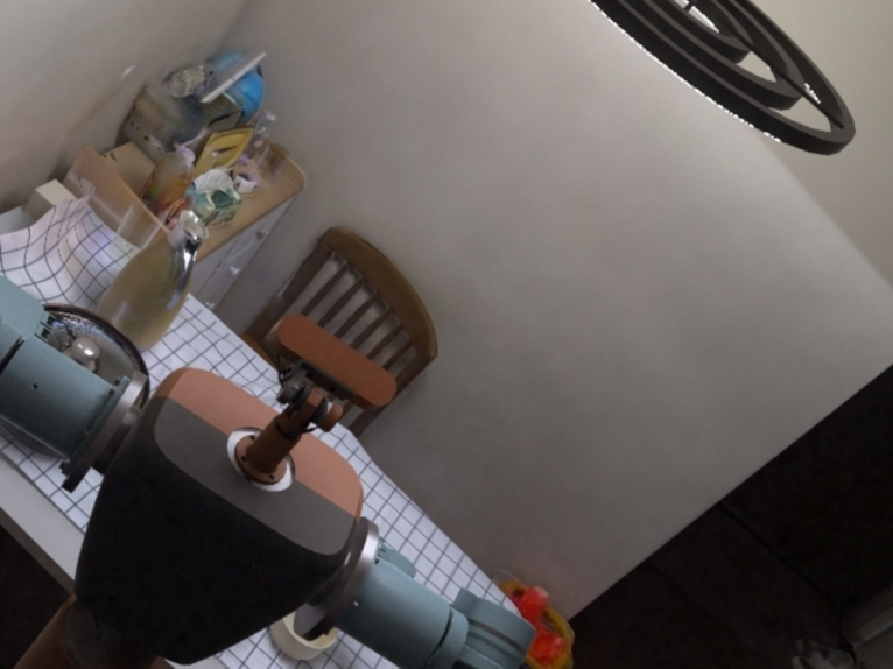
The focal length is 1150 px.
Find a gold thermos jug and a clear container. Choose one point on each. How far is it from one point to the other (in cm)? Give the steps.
Gold thermos jug: at (135, 314), depth ≈ 213.8 cm
Clear container: at (139, 219), depth ≈ 228.6 cm
Offset across the image ≈ 18.6 cm
Depth offset = 228.6 - 213.8 = 14.8 cm
Straight-line distance = √(offset across the image² + depth offset²) = √(18.6² + 14.8²) = 23.8 cm
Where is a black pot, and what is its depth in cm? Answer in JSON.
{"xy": [65, 307], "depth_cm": 200.5}
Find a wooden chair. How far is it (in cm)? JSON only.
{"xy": [385, 284], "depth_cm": 287.3}
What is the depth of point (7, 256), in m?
2.166
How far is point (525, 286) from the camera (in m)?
2.757
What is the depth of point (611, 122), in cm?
252.7
